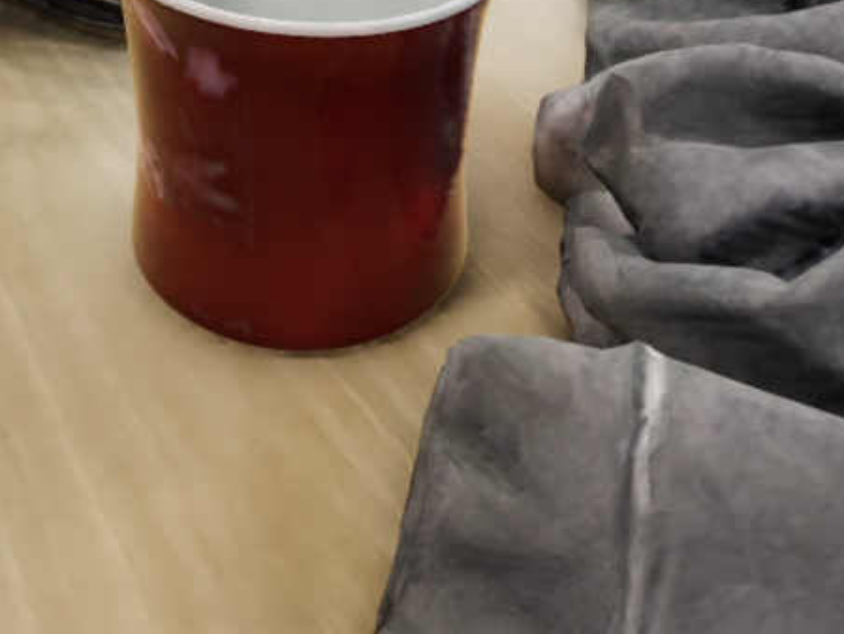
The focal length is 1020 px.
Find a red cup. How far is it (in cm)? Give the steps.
Pixel: (320, 143)
Edges: (129, 65), (467, 119)
Size in pixels = √((467 - 129)² + (119 - 65)²) = 342 px
Real size ≈ 7.7 cm
Depth = focal length × real size / size in pixels = 1020 × 7.7 / 342 = 23.0 cm
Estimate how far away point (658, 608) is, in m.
0.186
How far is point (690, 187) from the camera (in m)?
0.223
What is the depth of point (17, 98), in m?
0.320
